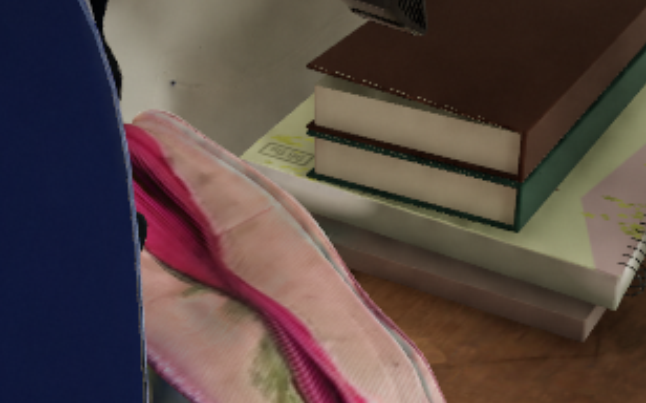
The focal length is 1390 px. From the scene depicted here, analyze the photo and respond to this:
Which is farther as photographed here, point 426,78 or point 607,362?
point 426,78

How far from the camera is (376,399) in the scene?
36.8 cm

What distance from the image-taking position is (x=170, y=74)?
0.722m

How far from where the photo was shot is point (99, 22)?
363 mm

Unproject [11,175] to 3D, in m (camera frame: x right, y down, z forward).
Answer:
(-0.068, -0.006, 0.307)

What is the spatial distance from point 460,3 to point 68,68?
436mm

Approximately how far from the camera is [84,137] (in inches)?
11.76

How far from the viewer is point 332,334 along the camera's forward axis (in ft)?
1.262

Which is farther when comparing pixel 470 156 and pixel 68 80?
pixel 470 156

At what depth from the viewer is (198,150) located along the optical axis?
1.643 feet

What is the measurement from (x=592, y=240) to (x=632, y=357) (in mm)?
57

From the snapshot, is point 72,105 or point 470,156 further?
point 470,156

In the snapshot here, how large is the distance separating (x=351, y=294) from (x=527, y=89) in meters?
0.246

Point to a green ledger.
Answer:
(368, 168)

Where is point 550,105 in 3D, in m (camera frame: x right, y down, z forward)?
(0.100, -0.042, 0.612)

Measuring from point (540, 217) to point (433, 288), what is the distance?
0.059m

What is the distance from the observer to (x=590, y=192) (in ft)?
2.118

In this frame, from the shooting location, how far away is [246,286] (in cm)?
41.4

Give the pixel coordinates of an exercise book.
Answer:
(405,265)
